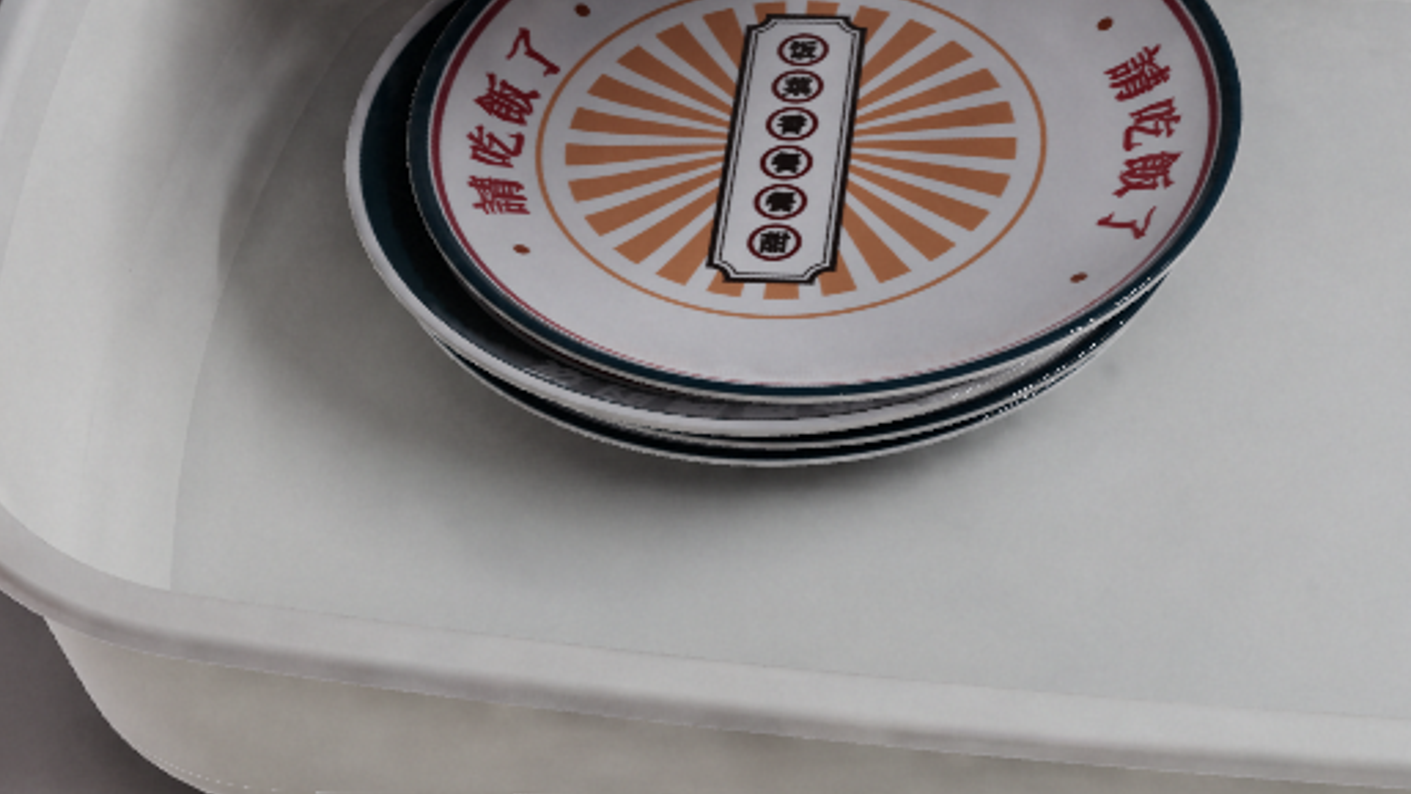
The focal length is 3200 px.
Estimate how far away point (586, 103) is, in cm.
72.0
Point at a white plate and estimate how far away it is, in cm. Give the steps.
Location: (668, 207)
Edge pixels: (409, 129), (1242, 129)
Size in the image = 1242 − 409 = 833 px
True size ≈ 17.9 cm
Depth = focal length × true size ÷ size in the image = 3200 × 17.9 ÷ 833 = 68.8 cm
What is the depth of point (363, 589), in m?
0.661
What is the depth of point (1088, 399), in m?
0.684
